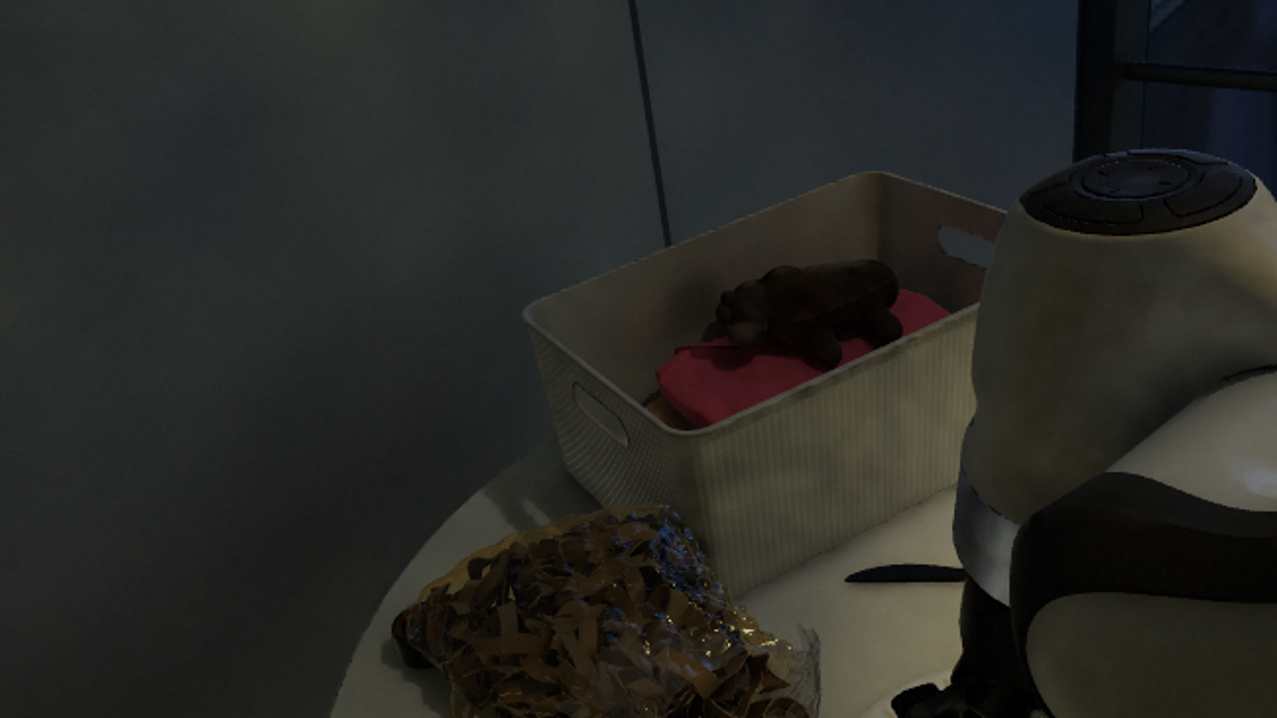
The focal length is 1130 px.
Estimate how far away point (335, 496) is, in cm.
120.6
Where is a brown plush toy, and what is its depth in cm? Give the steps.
Location: (793, 319)
Endpoints: (720, 322), (889, 309)
Apparent size = √((889 - 720)² + (322 - 309)²) = 169 px
Physical size ≈ 14.3 cm
Distance = focal length · physical size / apparent size = 1130 · 14.3 / 169 = 95.6 cm
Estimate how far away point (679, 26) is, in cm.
134.2
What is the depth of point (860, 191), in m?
1.065
